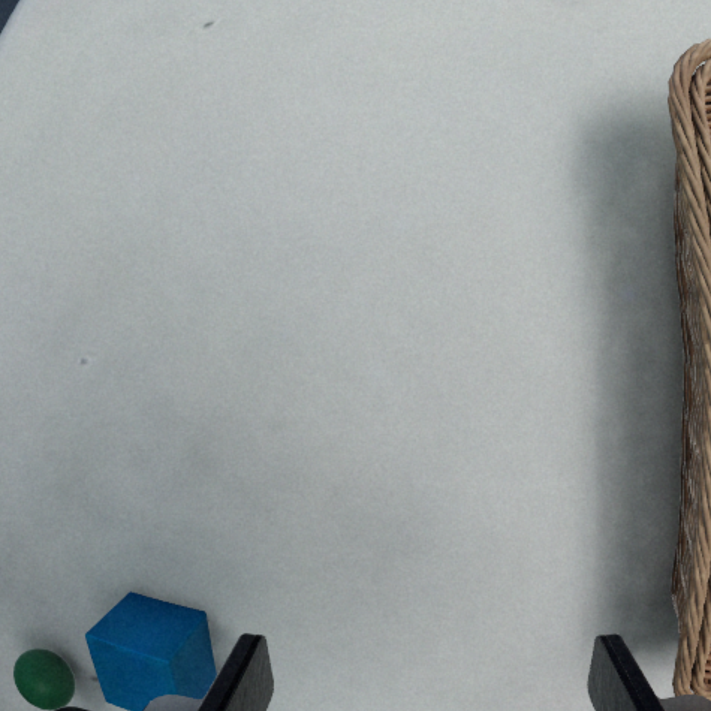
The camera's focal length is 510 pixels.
Figure out whether the green ball lies left or right of the hand. left
What vertical offset, in the gripper frame, lies between the green ball and the gripper's approach axis in cm? down: 13.5
Moving forward 6 centimeters along where it's aimed, does the hand stay short of the green ball? (yes/no) yes
Could you work out how far sideways the hand must move to line up with pixel (56, 680) in cm? left: 23.1
How far does the hand need to go straight ahead to be even with pixel (56, 680) in cm? Leave out the unit. 7.2
